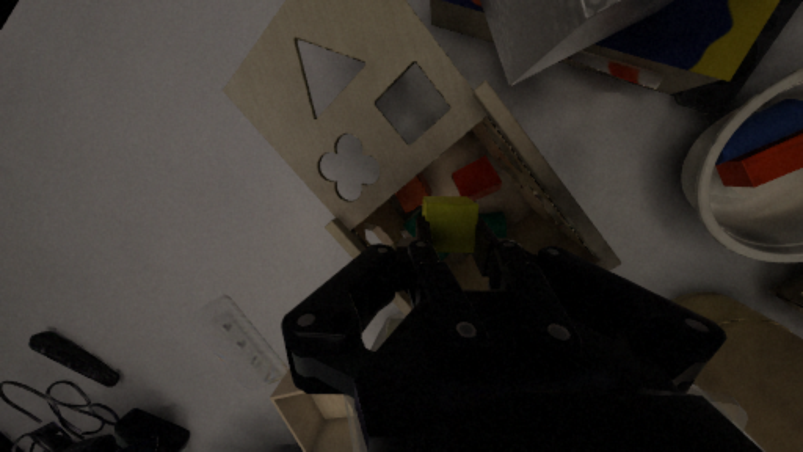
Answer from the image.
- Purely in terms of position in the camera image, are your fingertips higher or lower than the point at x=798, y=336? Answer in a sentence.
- The fingertips are higher in the camera image.
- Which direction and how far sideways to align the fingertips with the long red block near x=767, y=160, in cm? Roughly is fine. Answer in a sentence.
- Measured sideways from the fingers, the position of the long red block near x=767, y=160 is 28 cm right.
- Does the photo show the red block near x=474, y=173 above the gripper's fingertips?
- Yes.
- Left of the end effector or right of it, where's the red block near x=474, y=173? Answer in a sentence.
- The red block near x=474, y=173 lies to the gripper's right.
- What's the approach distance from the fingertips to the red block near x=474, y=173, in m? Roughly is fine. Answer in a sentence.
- Counting only the direction the gripper points, the red block near x=474, y=173 is ahead of the jaw tips by 0.10 m.
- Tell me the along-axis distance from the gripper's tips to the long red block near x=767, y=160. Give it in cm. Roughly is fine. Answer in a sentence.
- Moving straight along its axis, the tool tip reaches the level of the long red block near x=767, y=160 after 7 cm.
